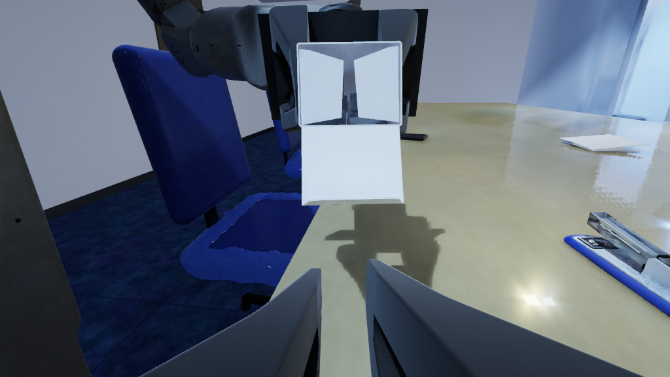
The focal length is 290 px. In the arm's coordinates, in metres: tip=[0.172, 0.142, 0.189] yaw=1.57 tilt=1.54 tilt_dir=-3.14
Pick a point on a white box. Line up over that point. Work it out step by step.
White box: at (370, 166)
Going straight down, the gripper lands: below the image
Offset right in the image ≈ 0.008 m
Offset up in the image ≈ 0.017 m
Image right, in the arm's axes = (cos(yaw), sin(yaw)) = (cos(1.57), sin(1.57)) = (0.001, 1.000)
Image up, in the arm's axes = (-sin(yaw), cos(yaw)) = (-1.000, 0.001)
Move = offset right * image right + offset up * image up = 0.008 * (0.001, 1.000) + 0.017 * (-1.000, 0.001) = (-0.017, 0.008) m
New position = tip + move = (0.172, 0.142) + (-0.017, 0.008) = (0.155, 0.150) m
Distance to move = sqrt((-0.017)^2 + 0.008^2) = 0.019 m
Lined up before moving (within 0.02 m)? 0.019 < 0.02, so yes
